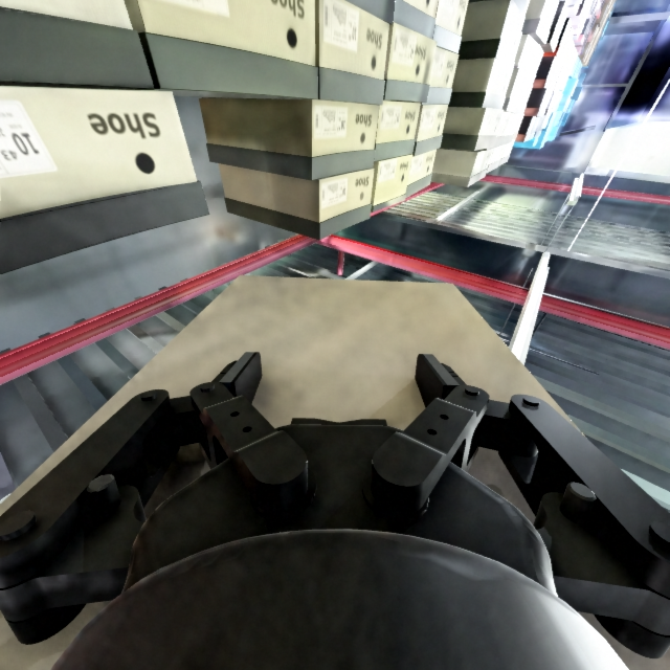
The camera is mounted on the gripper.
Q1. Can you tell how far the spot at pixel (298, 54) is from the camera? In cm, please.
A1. 38.5

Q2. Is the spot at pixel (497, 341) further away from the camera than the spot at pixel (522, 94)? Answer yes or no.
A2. No.

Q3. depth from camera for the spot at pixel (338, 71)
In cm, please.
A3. 45.3

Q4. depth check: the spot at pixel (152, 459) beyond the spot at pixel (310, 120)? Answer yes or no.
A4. No.

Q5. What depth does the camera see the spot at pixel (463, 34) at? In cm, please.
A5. 81.6

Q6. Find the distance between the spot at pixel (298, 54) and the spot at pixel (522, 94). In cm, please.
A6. 148.2

